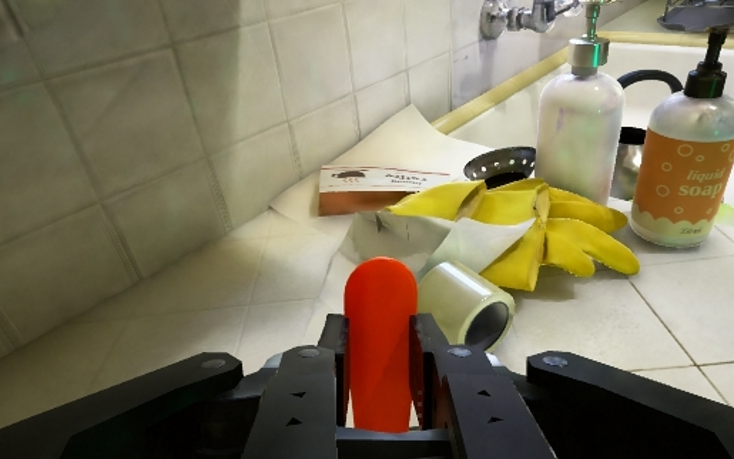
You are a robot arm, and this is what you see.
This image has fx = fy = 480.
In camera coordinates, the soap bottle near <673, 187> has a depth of 40.2 cm.
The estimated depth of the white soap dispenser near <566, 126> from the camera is 43.1 cm.
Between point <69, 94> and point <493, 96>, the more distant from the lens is point <493, 96>.
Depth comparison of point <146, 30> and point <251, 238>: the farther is point <251, 238>.
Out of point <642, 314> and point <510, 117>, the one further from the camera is point <510, 117>.
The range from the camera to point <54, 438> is 7.0 cm.
